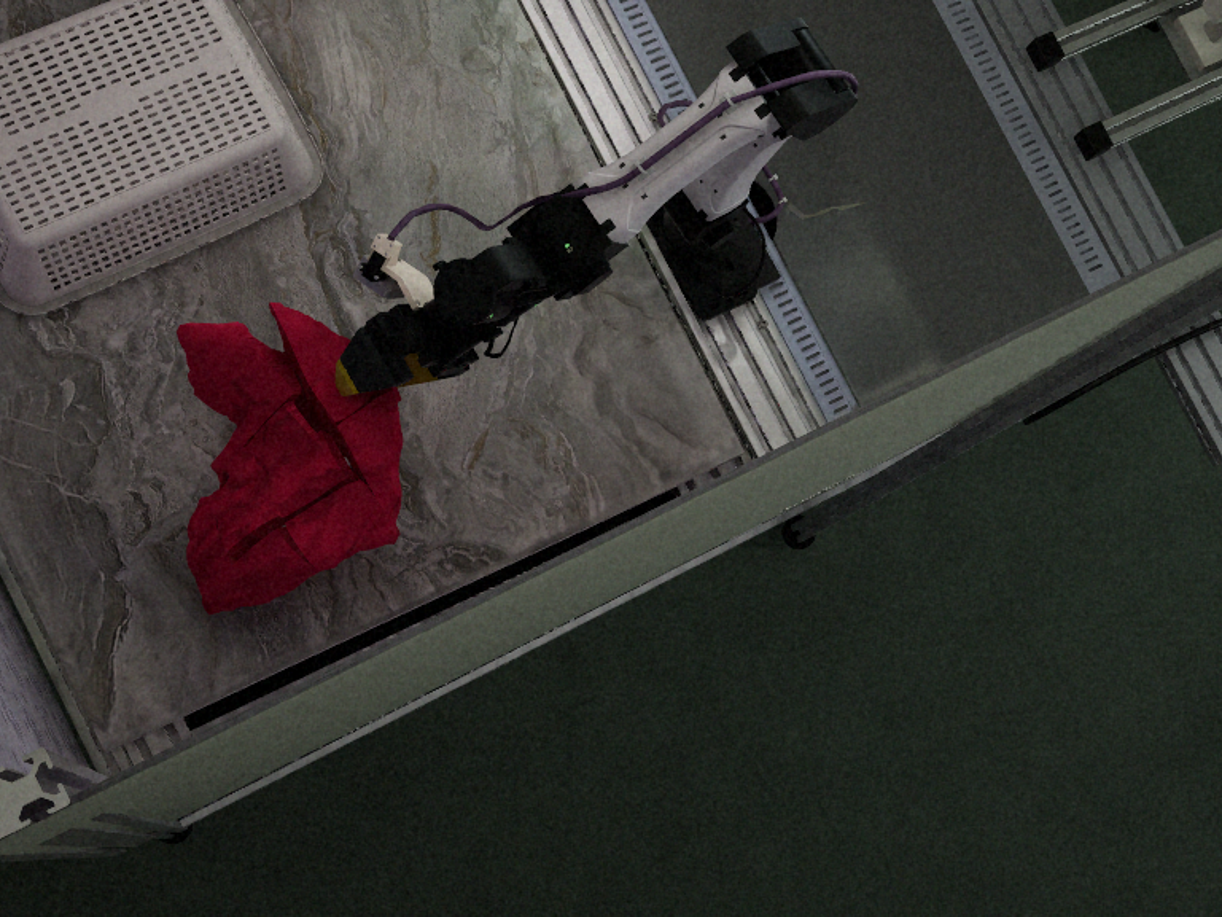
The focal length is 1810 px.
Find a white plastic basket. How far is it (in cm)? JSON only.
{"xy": [21, 268], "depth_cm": 173.0}
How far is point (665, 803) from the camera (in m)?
2.633
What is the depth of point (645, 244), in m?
1.974
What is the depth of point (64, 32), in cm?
174.4
